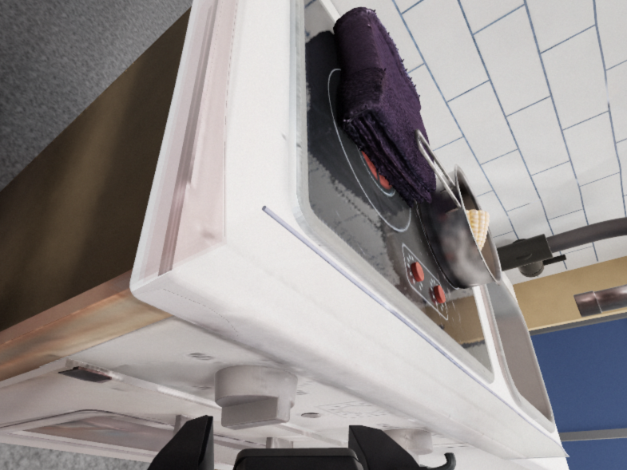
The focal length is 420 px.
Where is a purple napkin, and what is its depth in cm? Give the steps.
Location: (371, 61)
Edges: (359, 7), (396, 190)
Apparent size = sqrt((396 - 359)^2 + (190 - 7)^2) = 187 px
True size ≈ 11.4 cm
Distance from the camera = focal length * true size / apparent size = 420 * 11.4 / 187 = 25.6 cm
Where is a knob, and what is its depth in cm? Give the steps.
Location: (242, 394)
Edges: (215, 397), (295, 397)
Apparent size = 295 - 215 = 80 px
True size ≈ 3.8 cm
Distance from the camera = focal length * true size / apparent size = 420 * 3.8 / 80 = 19.9 cm
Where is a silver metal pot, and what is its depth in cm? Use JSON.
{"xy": [454, 199], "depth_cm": 28.2}
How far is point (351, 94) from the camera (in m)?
0.23
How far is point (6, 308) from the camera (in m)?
0.31
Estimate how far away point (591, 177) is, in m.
0.46
